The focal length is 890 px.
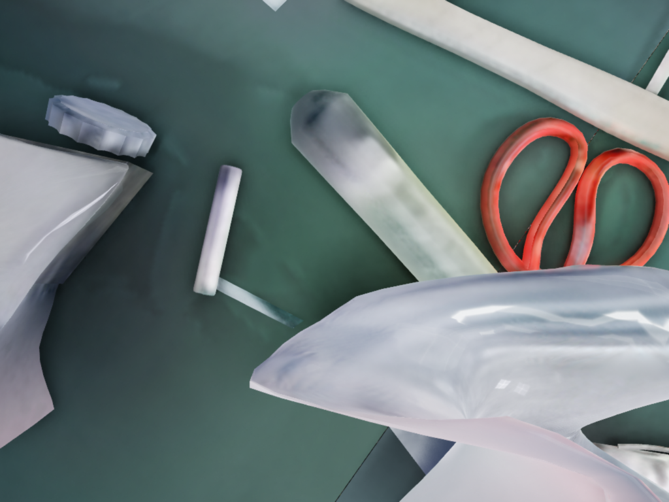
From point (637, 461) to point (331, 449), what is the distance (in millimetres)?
180

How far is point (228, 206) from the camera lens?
1.802 feet

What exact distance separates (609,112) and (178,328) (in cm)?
29.4

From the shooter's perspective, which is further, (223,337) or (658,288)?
(223,337)

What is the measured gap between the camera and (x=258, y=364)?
21.91 inches

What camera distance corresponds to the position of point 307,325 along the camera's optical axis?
1.822 feet

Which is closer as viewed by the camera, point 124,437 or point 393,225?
point 393,225

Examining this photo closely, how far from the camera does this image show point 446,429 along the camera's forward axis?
0.322 m

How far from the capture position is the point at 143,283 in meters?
0.564

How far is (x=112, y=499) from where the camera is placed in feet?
1.836

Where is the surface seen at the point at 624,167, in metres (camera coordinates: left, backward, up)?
(-0.178, -0.546, 0.052)

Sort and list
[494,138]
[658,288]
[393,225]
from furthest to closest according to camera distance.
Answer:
[494,138], [393,225], [658,288]

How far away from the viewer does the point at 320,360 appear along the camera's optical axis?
378 millimetres

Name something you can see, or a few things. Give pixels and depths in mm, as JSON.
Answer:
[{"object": "translucent bottle", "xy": [392, 198], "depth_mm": 512}, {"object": "flat white bar", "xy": [494, 50], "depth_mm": 532}, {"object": "scalloped disc", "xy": [87, 129], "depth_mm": 502}, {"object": "small whitish tube", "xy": [225, 184], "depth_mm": 548}, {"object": "red scissors", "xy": [584, 203], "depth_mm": 535}]

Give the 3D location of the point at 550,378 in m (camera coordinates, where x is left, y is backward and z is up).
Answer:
(-0.097, -0.400, -0.057)

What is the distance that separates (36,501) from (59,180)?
8.47 inches

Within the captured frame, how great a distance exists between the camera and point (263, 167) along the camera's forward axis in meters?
0.561

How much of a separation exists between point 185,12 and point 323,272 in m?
0.188
